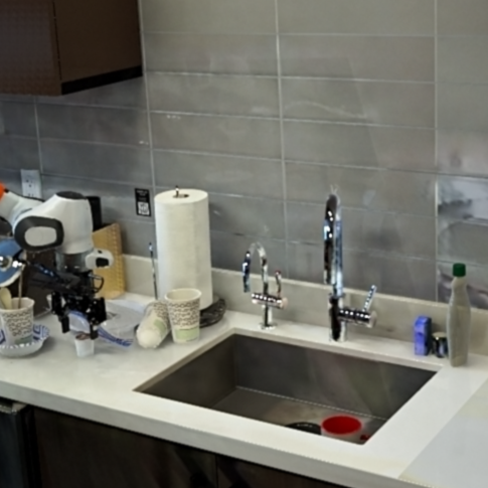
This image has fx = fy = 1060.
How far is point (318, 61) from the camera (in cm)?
248.2
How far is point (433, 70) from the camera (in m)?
2.338
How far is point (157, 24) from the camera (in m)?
2.698
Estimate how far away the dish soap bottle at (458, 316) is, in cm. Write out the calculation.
Actual size ≈ 23.5 cm
Edge pixels: (458, 262), (458, 366)
Apparent size = 366 - 262 = 104 px
Distance from the camera = focal length · actual size / apparent size = 1060 · 23.5 / 104 = 239.5 cm
